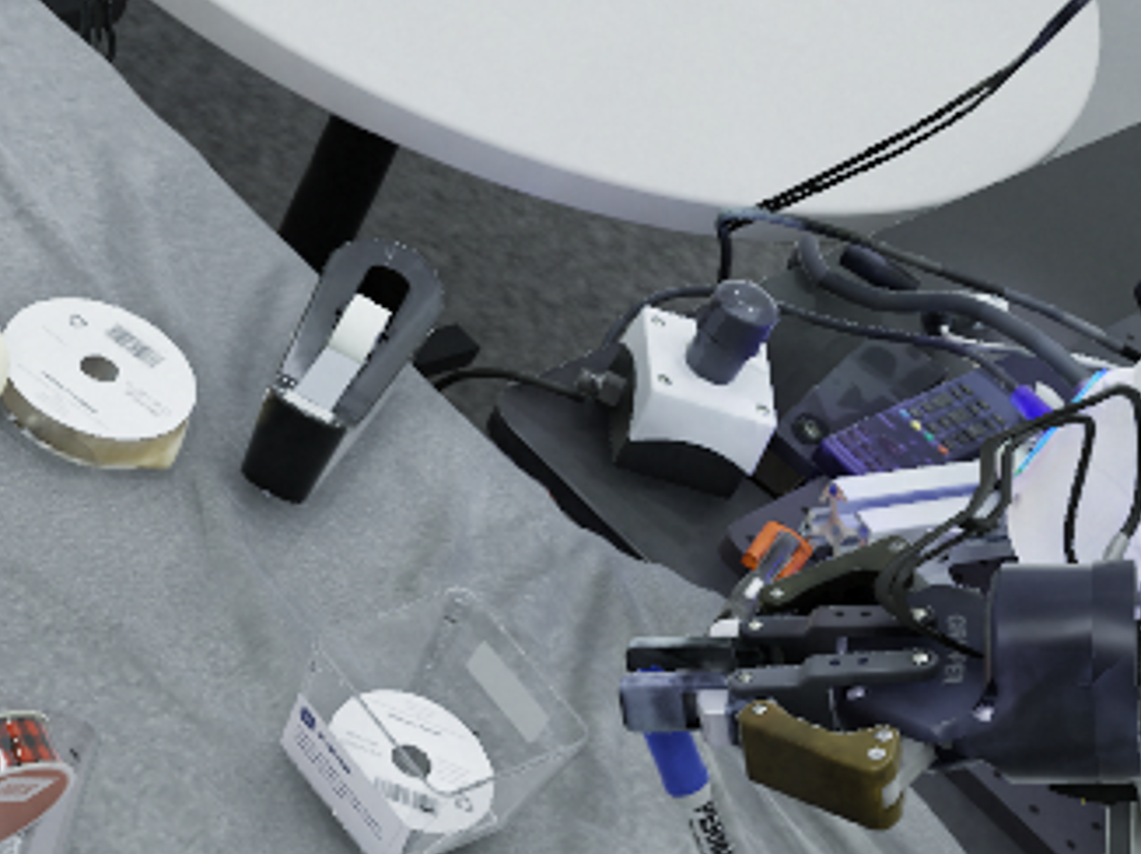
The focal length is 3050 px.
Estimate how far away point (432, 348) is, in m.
2.80
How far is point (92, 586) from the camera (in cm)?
143.1
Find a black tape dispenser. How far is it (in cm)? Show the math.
Pixel: (285, 456)
Opposite edges: (291, 346), (388, 395)
Size in pixels = √((388 − 291)² + (395 − 346)²) = 109 px
Physical size ≈ 5.4 cm
Distance = focal length × physical size ÷ size in pixels = 3050 × 5.4 ÷ 109 = 151.1 cm
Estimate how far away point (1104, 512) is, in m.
1.55
